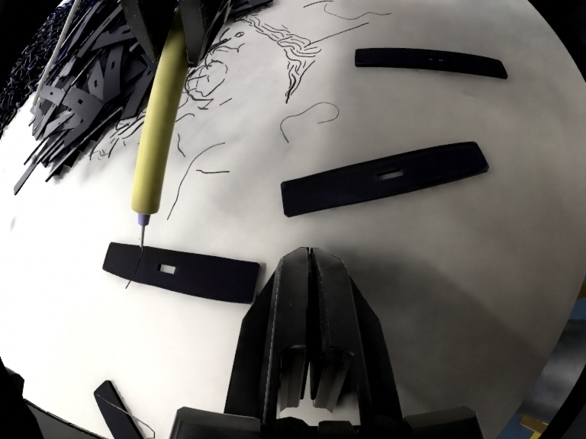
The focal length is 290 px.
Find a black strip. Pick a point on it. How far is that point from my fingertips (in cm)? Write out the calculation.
Where the fingertips would meet: at (309, 252), depth ~ 10.6 cm
Black strip: at (240, 273), depth ~ 11.7 cm
Ahead = object depth - fingertip depth = 11.7 - 10.6 = 1.1 cm
Right of the fingertips ~ -2.7 cm
Down from the fingertips ~ 1.0 cm
Total distance = sqrt(ahead**2 + right**2 + down**2) = sqrt(1.1**2 + (-2.7)**2 + 1.0**2) = 3.1 cm
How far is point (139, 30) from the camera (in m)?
0.075
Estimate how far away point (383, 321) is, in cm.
9.9
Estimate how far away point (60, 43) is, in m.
0.116
